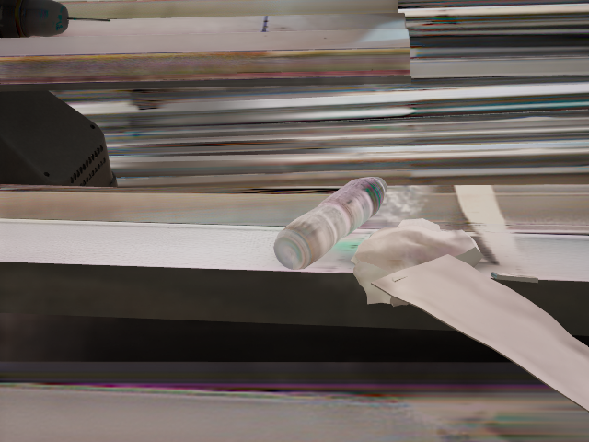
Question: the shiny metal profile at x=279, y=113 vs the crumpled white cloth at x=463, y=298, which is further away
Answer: shiny metal profile

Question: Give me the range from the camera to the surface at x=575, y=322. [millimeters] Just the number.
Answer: 773

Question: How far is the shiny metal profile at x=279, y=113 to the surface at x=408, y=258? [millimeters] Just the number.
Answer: 1540

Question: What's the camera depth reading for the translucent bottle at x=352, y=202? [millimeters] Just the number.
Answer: 806

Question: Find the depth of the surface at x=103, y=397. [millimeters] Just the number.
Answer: 781

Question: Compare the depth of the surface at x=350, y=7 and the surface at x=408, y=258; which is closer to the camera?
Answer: surface at x=408, y=258

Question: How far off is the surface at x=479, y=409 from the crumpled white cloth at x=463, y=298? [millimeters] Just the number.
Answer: 107

